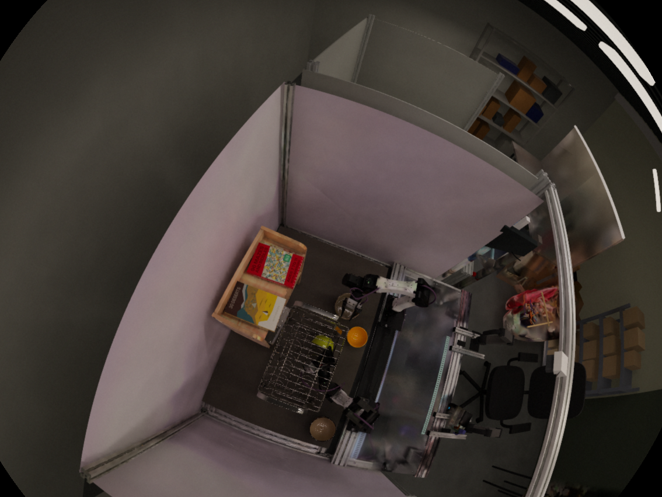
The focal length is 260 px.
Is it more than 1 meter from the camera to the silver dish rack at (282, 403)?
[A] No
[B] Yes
A

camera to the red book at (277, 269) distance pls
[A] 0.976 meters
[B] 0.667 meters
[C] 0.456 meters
A

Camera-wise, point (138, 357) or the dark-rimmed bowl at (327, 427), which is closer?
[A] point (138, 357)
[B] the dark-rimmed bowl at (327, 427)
A

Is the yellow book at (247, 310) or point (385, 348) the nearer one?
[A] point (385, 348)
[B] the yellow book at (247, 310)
B

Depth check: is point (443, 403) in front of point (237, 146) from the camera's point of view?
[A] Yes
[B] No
B

